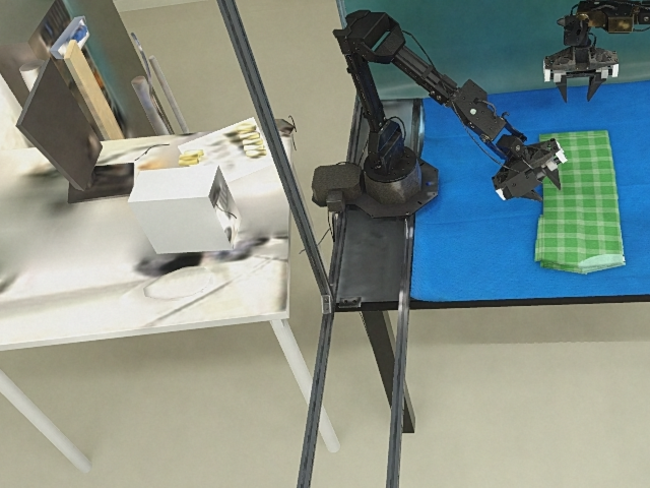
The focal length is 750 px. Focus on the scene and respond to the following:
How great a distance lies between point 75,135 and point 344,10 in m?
0.765

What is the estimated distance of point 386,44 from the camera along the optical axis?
4.722 ft

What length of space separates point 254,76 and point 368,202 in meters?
0.635

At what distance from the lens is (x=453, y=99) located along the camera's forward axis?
1.446m

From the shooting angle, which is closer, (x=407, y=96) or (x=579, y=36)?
(x=579, y=36)

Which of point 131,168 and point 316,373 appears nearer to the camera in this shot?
point 316,373

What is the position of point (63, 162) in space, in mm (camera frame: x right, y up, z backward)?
(-659, 206, -1904)

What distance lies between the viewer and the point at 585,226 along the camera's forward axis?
1592 millimetres

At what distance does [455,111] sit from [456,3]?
1.792 feet

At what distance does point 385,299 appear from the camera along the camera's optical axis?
5.239ft

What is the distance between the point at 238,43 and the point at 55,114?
918 millimetres

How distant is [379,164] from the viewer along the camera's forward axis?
166.0 centimetres

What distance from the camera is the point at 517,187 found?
1429 millimetres

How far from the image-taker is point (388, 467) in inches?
52.01

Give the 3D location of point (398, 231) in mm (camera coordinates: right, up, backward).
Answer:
(169, 29, -1720)

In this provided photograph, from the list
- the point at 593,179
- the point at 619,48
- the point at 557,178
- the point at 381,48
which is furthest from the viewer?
the point at 619,48

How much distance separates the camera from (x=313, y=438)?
4.561ft
